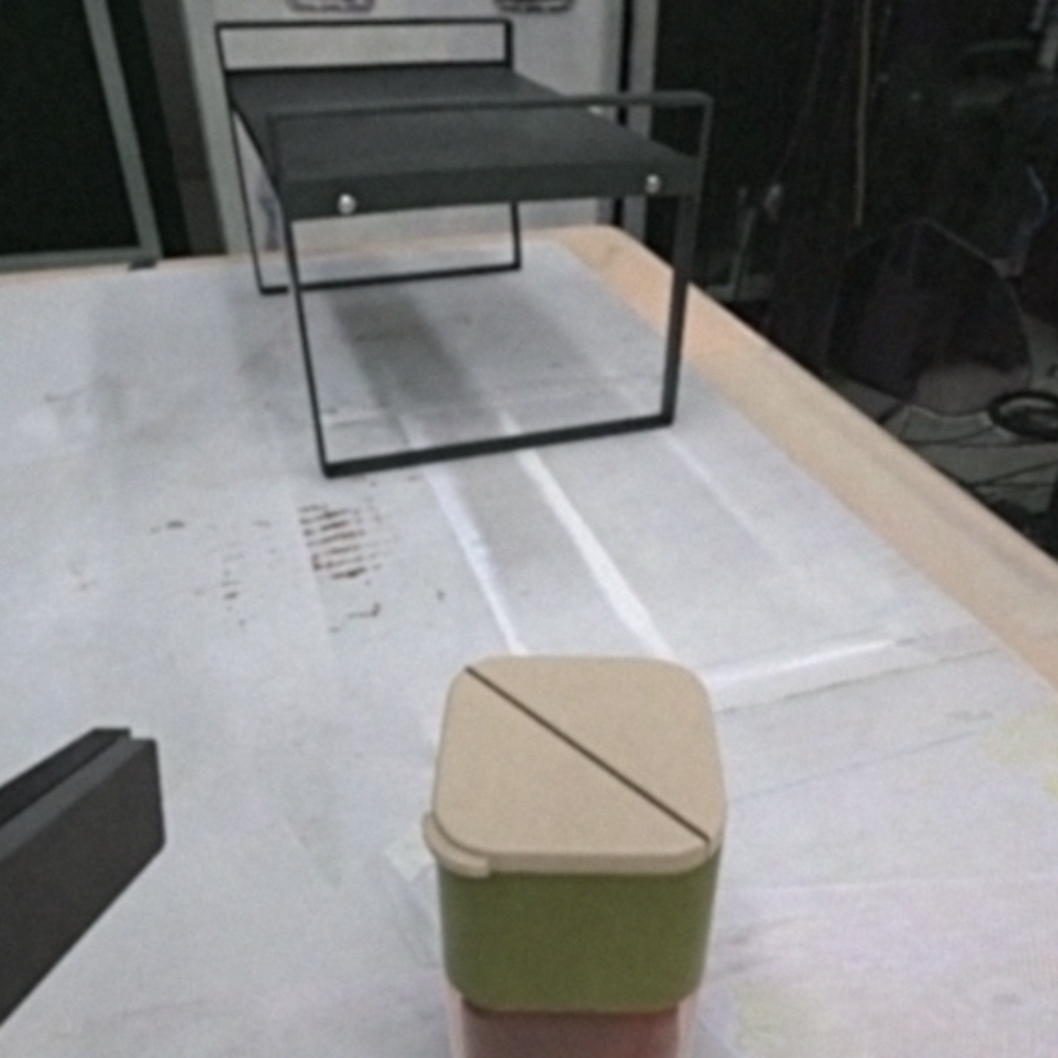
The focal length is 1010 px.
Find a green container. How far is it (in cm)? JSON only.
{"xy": [517, 822], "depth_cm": 19.3}
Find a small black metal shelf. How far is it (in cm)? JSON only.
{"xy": [412, 150], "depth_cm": 52.4}
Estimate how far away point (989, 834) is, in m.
0.36
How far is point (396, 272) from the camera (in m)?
0.83
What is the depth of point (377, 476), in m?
0.56
